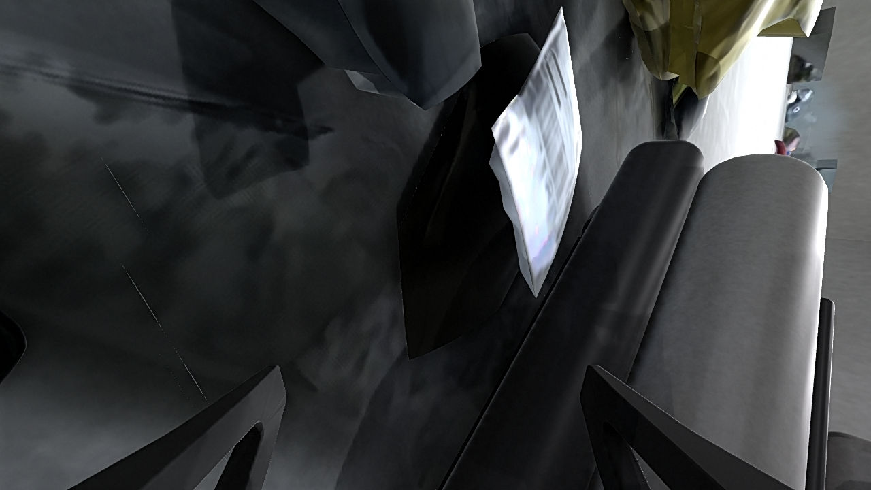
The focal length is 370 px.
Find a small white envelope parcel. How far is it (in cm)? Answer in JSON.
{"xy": [537, 211], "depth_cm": 22.7}
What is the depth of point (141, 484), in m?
0.060
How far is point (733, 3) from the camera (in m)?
0.338
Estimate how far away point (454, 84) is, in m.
0.190
